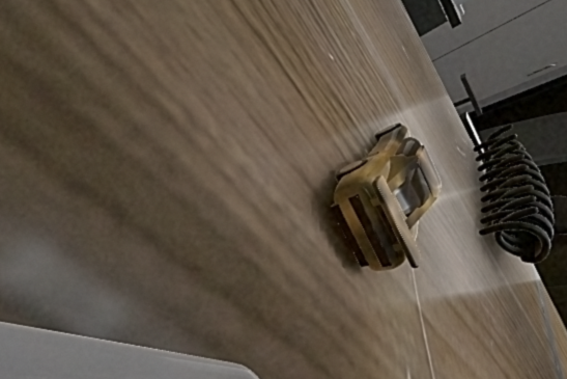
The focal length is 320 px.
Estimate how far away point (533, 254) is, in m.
0.183
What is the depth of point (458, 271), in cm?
14.0
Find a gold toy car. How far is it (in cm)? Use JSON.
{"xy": [376, 182], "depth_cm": 6.7}
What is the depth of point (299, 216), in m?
0.069
